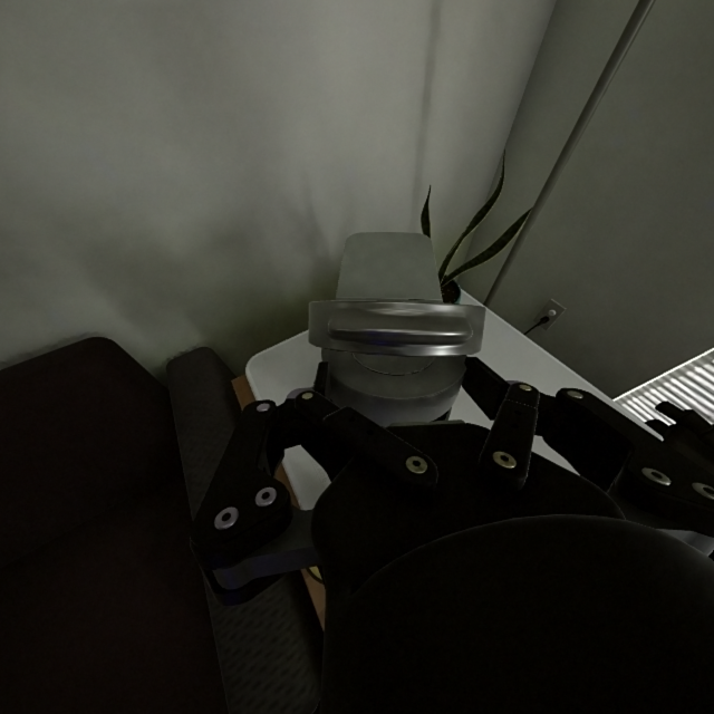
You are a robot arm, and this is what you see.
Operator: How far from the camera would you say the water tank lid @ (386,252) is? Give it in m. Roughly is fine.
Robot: 0.30m.
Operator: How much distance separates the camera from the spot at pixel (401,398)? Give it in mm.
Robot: Close to 133mm.
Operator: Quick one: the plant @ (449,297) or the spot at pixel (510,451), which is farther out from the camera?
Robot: Looks like the plant @ (449,297).
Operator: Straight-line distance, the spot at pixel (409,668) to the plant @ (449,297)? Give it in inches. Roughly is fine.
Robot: Just about 23in.
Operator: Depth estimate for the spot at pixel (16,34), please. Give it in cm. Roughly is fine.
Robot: 29cm or so.
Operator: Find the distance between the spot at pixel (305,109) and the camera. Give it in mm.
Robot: Its depth is about 478mm.
